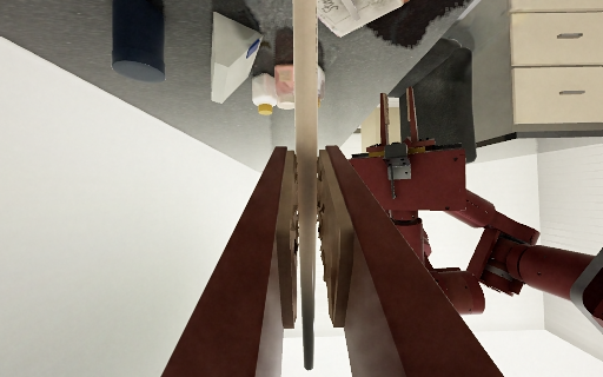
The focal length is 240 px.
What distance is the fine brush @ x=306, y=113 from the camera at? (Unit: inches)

Approximately 2.5 in.

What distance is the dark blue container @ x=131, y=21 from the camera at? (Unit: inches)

Approximately 10.2 in.

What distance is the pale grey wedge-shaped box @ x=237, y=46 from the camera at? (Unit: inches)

Approximately 12.0 in.

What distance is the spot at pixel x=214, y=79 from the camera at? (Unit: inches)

Approximately 12.9 in.

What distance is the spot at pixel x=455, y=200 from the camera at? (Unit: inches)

Approximately 11.1 in.

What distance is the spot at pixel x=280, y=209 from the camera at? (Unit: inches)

Approximately 1.5 in.

